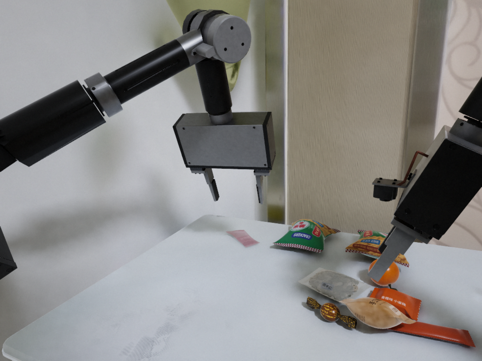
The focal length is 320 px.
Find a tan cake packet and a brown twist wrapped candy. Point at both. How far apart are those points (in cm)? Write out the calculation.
Tan cake packet: at (375, 314), depth ≈ 39.6 cm
Brown twist wrapped candy: at (327, 313), depth ≈ 44.0 cm
Gap across the image ≈ 4.9 cm
Depth gap = 44.0 - 39.6 = 4.4 cm
Distance = √(gap across the image² + depth gap²) = √(4.9² + 4.4²) = 6.6 cm
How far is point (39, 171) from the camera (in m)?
0.554
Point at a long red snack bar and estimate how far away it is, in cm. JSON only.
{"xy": [440, 331], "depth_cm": 40.9}
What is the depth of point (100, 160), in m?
0.659
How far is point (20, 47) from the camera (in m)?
0.511
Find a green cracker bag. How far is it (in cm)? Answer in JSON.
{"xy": [309, 232], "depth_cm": 65.9}
